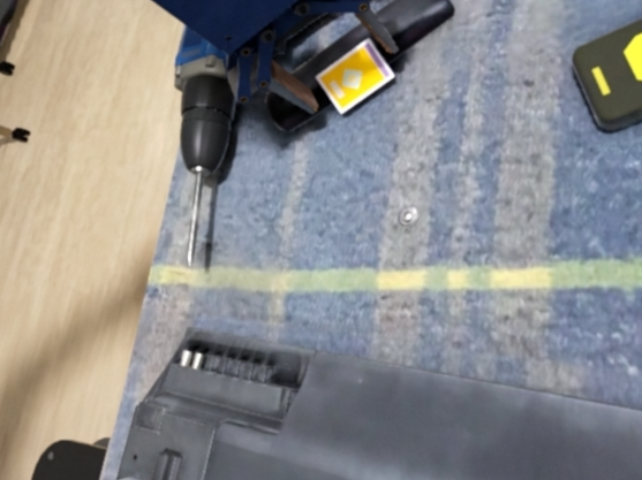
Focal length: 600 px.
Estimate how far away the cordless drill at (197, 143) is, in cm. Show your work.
True span ≈ 3.9 cm
Endpoints: (179, 145), (228, 141)
Span in pixels = sqrt((228 - 179)^2 + (145 - 141)^2) = 49 px
Depth = focal length * true span / span in pixels = 600 * 3.9 / 49 = 47.8 cm
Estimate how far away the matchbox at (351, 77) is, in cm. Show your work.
True span ≈ 5.2 cm
Endpoints: (328, 94), (382, 56)
Span in pixels = sqrt((382 - 328)^2 + (94 - 56)^2) = 66 px
Depth = focal length * true span / span in pixels = 600 * 5.2 / 66 = 47.3 cm
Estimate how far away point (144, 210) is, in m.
1.75
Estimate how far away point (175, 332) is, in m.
0.49
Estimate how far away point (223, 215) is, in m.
0.51
